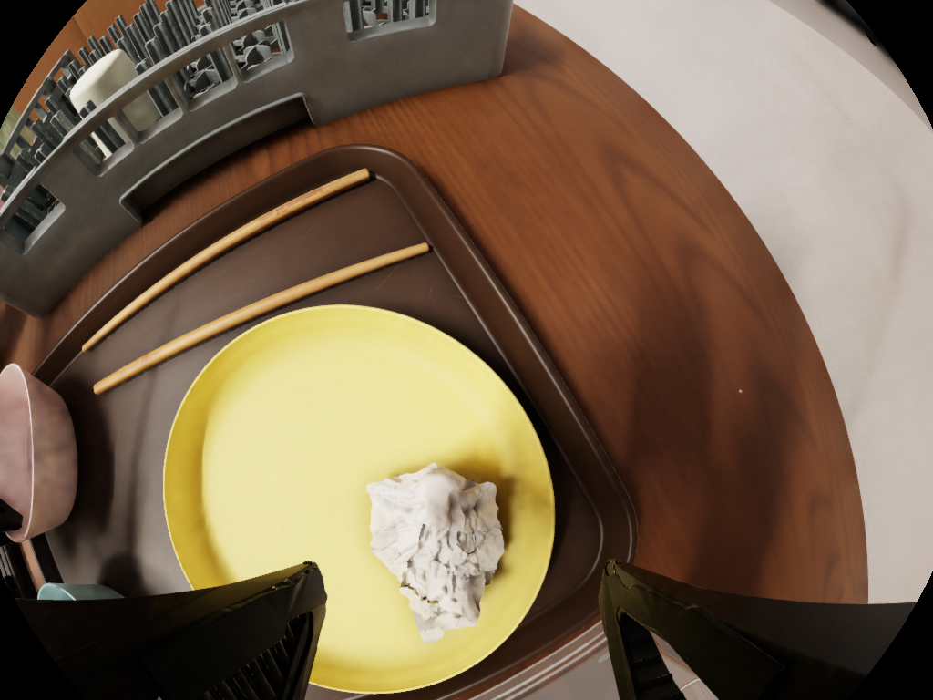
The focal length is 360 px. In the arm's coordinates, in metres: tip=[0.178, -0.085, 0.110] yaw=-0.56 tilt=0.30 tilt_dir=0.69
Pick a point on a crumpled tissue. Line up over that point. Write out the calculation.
Crumpled tissue: pixel (417, 538)
Spot straight below the gripper: (447, 535)
Gap right in the picture ≈ -0.012 m
Gap up in the picture ≈ 0.000 m
Picture right, in the arm's axes = (cos(yaw), sin(yaw)) = (cos(-0.56), sin(-0.56)) = (0.847, -0.531)
Picture up, in the arm's axes = (-sin(yaw), cos(yaw)) = (0.531, 0.847)
Move = gap right * picture right + gap up * picture up = -0.012 * (0.847, -0.531) + 0.000 * (0.531, 0.847) = (-0.010, 0.006) m
Target = tip + move = (0.178, -0.085) + (-0.010, 0.006) = (0.168, -0.079) m
Distance to move = sqrt((-0.010)^2 + 0.006^2) = 0.012 m
Lined up already (within 0.02 m)? 0.012 < 0.02, so yes
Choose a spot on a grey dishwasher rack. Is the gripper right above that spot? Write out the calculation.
Grey dishwasher rack: pixel (314, 80)
Spot straight below the gripper: (447, 535)
Gap right in the picture ≈ -0.095 m
Gap up in the picture ≈ 0.253 m
Picture right, in the arm's axes = (cos(yaw), sin(yaw)) = (cos(-0.56), sin(-0.56)) = (0.847, -0.531)
Picture up, in the arm's axes = (-sin(yaw), cos(yaw)) = (0.531, 0.847)
Move = gap right * picture right + gap up * picture up = -0.095 * (0.847, -0.531) + 0.253 * (0.531, 0.847) = (0.054, 0.265) m
Target = tip + move = (0.178, -0.085) + (0.054, 0.265) = (0.232, 0.180) m
Distance to move = sqrt(0.054^2 + 0.265^2) = 0.270 m
Lined up (within 0.02 m)? 0.270 >= 0.02, so no
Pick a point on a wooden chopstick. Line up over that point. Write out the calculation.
Wooden chopstick: pixel (348, 180)
Spot straight below the gripper: (447, 535)
Gap right in the picture ≈ -0.061 m
Gap up in the picture ≈ 0.182 m
Picture right, in the arm's axes = (cos(yaw), sin(yaw)) = (cos(-0.56), sin(-0.56)) = (0.847, -0.531)
Picture up, in the arm's axes = (-sin(yaw), cos(yaw)) = (0.531, 0.847)
Move = gap right * picture right + gap up * picture up = -0.061 * (0.847, -0.531) + 0.182 * (0.531, 0.847) = (0.045, 0.187) m
Target = tip + move = (0.178, -0.085) + (0.045, 0.187) = (0.223, 0.102) m
Distance to move = sqrt(0.045^2 + 0.187^2) = 0.192 m
Lined up already (within 0.02 m)? 0.192 >= 0.02, so no
